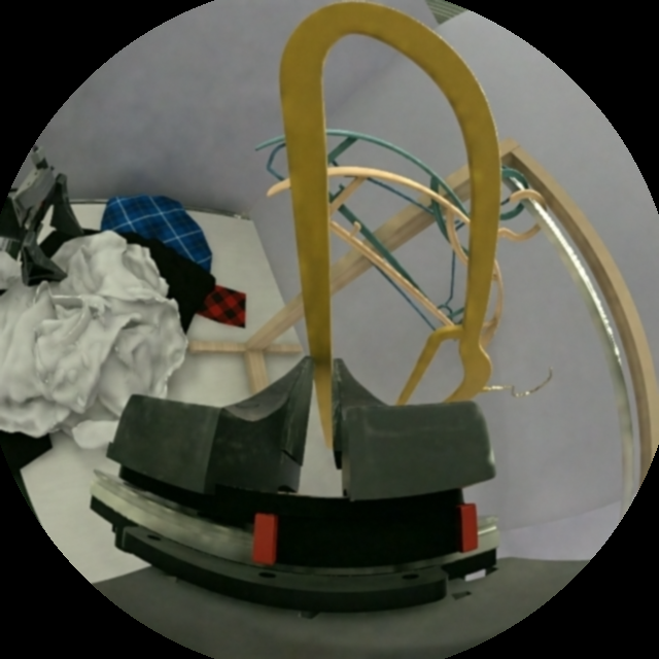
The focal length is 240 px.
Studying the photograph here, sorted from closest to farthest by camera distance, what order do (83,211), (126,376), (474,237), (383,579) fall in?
(383,579)
(474,237)
(126,376)
(83,211)

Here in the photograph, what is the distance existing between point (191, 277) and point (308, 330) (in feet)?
1.43

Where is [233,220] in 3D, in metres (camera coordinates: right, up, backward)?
(-0.305, 0.344, -0.667)

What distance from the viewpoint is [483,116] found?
4.0cm

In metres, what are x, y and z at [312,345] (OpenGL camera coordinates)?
(-0.009, -0.009, -0.131)

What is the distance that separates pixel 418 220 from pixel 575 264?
0.19 meters

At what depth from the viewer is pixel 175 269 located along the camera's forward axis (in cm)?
41.8

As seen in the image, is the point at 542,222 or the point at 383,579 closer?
the point at 383,579

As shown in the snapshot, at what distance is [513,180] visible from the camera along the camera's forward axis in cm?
17.1

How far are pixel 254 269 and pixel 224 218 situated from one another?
206 mm

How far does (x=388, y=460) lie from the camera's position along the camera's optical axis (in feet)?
0.09

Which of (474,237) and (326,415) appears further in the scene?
(326,415)

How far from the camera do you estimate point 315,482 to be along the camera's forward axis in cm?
47.6

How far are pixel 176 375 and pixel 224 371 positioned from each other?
105 mm

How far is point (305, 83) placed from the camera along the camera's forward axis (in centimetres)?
4.1

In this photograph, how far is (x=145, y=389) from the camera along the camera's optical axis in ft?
1.00

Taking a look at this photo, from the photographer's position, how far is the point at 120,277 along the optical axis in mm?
268
